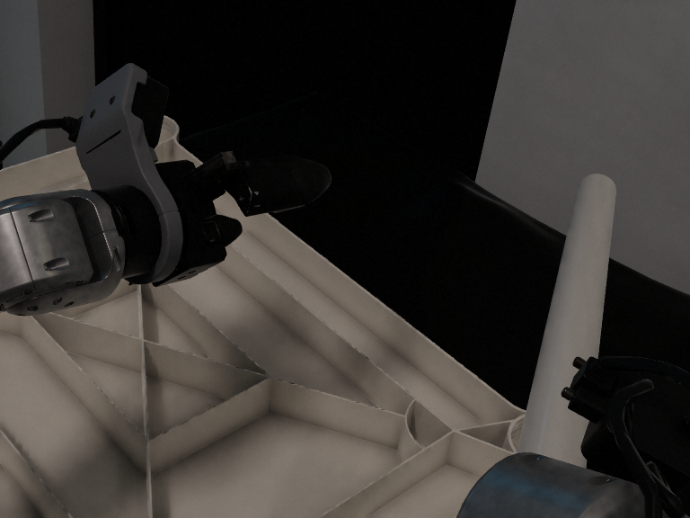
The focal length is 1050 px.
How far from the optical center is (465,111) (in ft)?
3.929

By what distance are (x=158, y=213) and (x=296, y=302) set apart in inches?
12.41

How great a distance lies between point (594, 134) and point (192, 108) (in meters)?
0.916

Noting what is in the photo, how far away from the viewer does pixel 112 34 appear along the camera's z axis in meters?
1.881

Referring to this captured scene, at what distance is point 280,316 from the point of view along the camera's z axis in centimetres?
88.7

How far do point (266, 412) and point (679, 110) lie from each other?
0.498 meters

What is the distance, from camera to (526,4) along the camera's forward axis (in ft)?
3.544

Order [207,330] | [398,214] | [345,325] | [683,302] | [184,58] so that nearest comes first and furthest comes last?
1. [207,330]
2. [345,325]
3. [683,302]
4. [398,214]
5. [184,58]

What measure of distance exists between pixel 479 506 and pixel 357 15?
1.229 metres

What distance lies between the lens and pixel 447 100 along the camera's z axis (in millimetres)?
1398

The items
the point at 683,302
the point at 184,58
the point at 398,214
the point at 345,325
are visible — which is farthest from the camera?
the point at 184,58

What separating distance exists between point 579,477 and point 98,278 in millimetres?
314

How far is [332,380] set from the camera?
0.842 m

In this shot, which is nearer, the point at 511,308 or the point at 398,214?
the point at 511,308

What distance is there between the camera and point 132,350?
2.663 ft

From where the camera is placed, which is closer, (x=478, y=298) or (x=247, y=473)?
(x=247, y=473)

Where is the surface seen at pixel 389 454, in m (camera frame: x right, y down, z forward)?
(0.033, 0.146, 0.787)

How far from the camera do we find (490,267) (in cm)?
98.8

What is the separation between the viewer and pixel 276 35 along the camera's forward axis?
62.82 inches

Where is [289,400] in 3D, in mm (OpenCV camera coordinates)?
(-42, 107, 794)

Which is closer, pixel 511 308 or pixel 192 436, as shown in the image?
pixel 192 436

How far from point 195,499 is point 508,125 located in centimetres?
59.8

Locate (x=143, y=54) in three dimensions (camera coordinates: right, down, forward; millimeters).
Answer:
(-358, -362, 1870)
